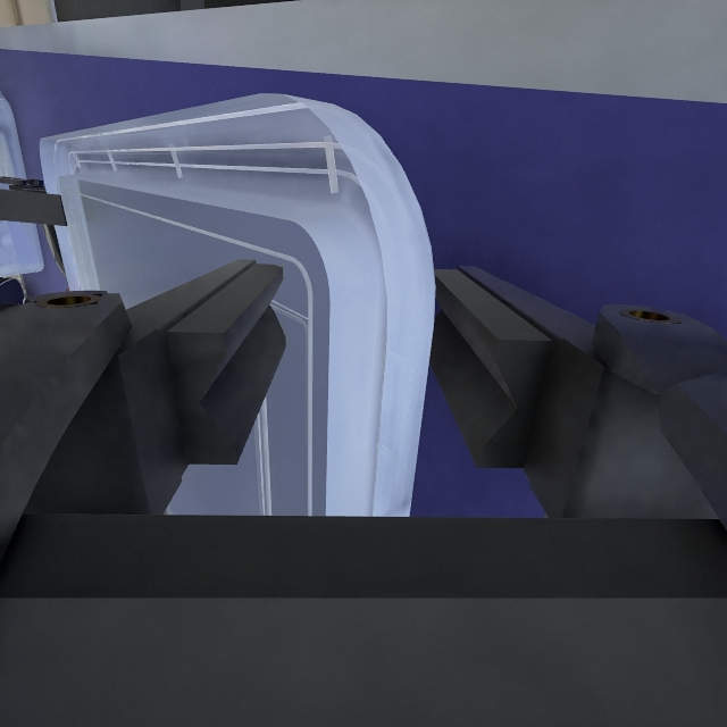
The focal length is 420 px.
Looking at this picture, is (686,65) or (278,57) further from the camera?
(278,57)

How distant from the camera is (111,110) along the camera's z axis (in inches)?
11.50

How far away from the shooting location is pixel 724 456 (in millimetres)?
23

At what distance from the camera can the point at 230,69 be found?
0.181 m

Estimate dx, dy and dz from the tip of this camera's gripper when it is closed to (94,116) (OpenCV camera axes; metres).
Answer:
(-0.205, -0.175, 0.210)

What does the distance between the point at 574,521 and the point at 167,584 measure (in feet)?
0.070

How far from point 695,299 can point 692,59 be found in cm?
4.5

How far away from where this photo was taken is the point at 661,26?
0.079 meters

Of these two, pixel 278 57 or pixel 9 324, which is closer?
pixel 9 324

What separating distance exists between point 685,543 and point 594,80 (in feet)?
0.333

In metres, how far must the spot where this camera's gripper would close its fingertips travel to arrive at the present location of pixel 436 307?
0.034

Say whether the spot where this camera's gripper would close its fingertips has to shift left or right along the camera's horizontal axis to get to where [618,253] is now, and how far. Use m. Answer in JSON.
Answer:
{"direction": "right", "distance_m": 0.059}

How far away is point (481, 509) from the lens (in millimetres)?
142

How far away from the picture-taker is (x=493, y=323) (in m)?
0.064

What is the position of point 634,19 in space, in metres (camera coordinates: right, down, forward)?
(0.053, -0.067, 0.081)

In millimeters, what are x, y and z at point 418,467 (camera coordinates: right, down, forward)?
(21, 40, 160)

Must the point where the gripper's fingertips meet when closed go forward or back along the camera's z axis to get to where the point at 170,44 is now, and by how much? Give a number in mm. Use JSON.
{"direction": "forward", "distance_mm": 100}

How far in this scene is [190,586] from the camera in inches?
0.75

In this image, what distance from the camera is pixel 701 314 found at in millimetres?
86

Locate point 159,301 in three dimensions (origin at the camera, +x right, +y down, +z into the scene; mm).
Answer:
(-32, -10, 65)

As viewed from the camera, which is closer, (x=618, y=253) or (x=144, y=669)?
(x=144, y=669)

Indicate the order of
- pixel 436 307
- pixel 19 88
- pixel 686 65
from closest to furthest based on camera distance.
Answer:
pixel 686 65 → pixel 436 307 → pixel 19 88

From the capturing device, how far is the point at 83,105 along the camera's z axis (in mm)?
333

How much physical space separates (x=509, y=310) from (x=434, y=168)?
7.0cm

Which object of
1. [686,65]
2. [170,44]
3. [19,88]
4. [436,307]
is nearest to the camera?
[686,65]

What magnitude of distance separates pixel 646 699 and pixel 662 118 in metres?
0.103
